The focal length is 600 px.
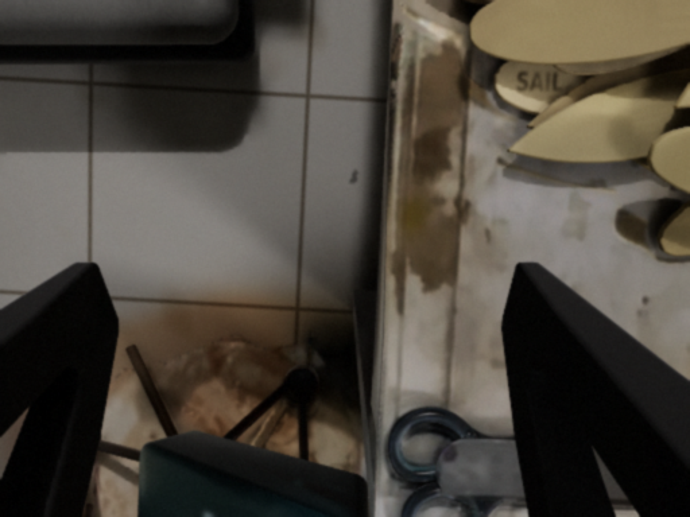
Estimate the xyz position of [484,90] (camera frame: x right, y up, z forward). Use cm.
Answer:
(6.0, 7.2, 26.0)

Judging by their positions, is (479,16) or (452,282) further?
(452,282)

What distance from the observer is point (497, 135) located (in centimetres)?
26.2

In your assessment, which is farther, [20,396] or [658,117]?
[658,117]

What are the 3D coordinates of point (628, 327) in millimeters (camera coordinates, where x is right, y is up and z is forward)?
(128, -31, 271)

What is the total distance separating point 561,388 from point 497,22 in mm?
207

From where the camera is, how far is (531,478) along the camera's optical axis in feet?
0.265

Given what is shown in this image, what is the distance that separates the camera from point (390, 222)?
0.268 m

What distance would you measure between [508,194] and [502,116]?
0.034 m

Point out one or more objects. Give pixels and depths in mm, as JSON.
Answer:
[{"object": "dark ring", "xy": [430, 470], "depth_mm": 273}]

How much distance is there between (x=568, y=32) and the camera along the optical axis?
0.236 meters

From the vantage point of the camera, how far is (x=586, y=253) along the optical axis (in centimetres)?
26.7

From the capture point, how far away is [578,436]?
7.8 centimetres

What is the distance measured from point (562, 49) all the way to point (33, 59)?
73.7 centimetres

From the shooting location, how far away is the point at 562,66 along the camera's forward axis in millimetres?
243

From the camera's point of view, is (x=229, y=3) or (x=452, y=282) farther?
(x=229, y=3)

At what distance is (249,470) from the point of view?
1.902 ft

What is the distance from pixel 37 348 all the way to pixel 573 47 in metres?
0.229
